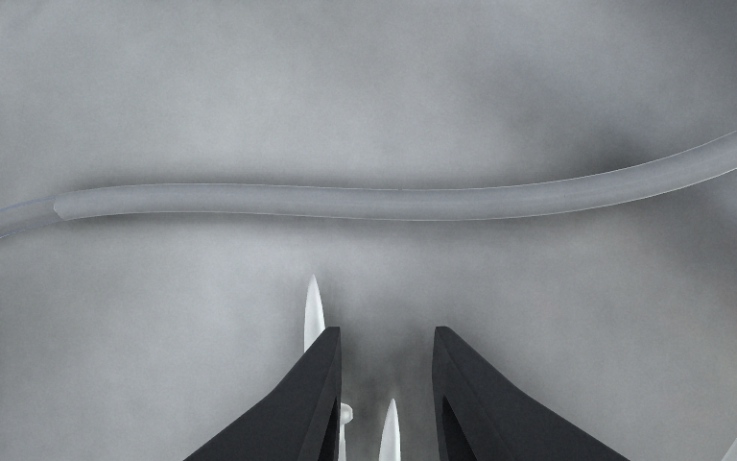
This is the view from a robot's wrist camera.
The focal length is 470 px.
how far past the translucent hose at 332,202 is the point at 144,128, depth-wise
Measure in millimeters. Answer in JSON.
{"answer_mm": 20}
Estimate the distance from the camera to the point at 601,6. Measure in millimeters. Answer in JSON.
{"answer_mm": 120}
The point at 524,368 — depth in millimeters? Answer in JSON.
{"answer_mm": 115}
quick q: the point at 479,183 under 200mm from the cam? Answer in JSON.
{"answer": true}
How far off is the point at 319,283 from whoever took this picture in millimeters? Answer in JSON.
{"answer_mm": 115}
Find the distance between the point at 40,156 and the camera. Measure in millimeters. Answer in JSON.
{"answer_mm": 117}
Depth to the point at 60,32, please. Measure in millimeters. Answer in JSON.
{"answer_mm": 118}
